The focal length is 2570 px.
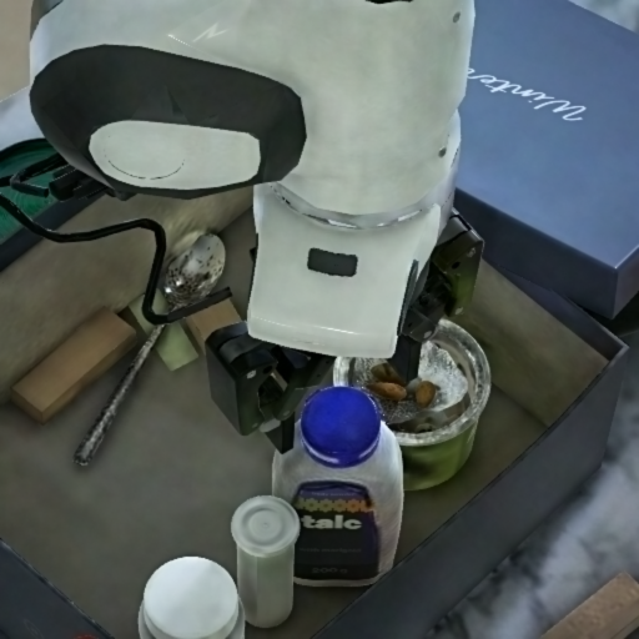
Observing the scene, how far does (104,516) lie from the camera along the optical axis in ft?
4.616

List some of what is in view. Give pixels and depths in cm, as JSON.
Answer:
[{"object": "almond", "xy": [388, 388], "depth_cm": 139.2}, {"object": "metal utensil", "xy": [196, 262], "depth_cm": 150.1}, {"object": "wooden block", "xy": [99, 336], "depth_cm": 145.6}]

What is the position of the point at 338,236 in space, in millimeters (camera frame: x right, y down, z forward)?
(8, -35, 1080)

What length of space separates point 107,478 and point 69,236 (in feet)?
0.933

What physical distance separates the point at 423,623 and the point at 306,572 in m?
0.068

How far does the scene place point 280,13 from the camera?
3.224 feet

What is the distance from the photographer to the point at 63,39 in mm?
1007

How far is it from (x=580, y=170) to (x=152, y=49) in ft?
1.565

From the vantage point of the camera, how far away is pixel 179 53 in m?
0.996

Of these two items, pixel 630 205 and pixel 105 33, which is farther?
pixel 630 205

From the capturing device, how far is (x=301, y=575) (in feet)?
4.506

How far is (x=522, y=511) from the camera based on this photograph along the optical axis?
136.4 centimetres

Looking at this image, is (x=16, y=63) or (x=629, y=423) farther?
(x=16, y=63)

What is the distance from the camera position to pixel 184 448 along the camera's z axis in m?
1.433

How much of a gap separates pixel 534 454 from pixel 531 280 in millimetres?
105

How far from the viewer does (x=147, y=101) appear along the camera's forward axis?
99.6cm

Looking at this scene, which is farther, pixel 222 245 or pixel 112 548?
pixel 222 245

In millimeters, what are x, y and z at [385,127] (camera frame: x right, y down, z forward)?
(26, -76, 1022)
